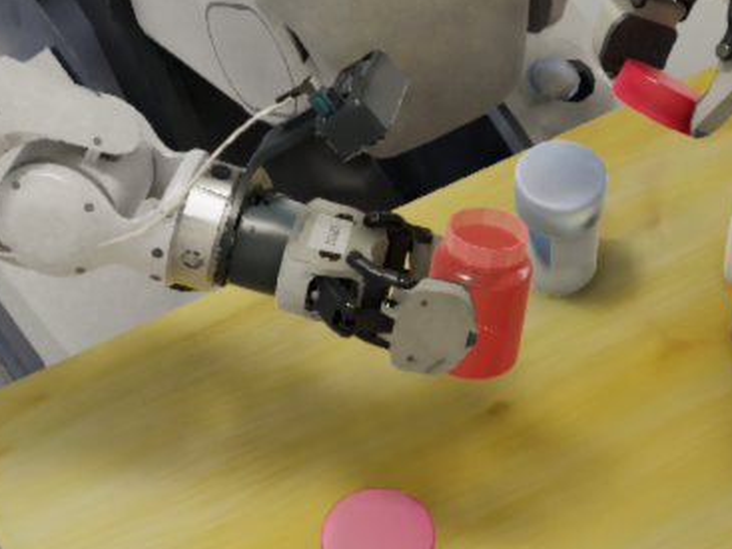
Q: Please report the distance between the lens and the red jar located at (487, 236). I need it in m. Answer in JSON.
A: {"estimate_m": 1.25}
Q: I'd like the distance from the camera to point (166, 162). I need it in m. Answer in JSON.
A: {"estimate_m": 1.30}
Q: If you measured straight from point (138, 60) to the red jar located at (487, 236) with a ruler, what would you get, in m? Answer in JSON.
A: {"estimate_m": 0.75}
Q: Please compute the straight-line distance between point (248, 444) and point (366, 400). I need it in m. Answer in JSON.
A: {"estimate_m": 0.08}
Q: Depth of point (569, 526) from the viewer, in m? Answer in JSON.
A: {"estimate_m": 1.35}
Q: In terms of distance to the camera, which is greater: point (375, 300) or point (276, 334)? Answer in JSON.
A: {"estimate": "point (276, 334)"}
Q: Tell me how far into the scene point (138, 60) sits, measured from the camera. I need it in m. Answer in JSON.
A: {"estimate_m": 1.93}
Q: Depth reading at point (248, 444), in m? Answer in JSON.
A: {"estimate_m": 1.39}
